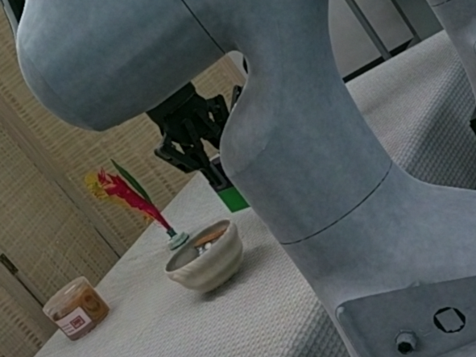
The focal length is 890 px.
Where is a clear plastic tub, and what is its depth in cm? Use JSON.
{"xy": [70, 321], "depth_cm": 139.6}
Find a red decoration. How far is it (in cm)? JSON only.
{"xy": [97, 182], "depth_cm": 147.3}
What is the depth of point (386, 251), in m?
0.649
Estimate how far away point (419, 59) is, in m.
1.539
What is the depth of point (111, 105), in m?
0.620
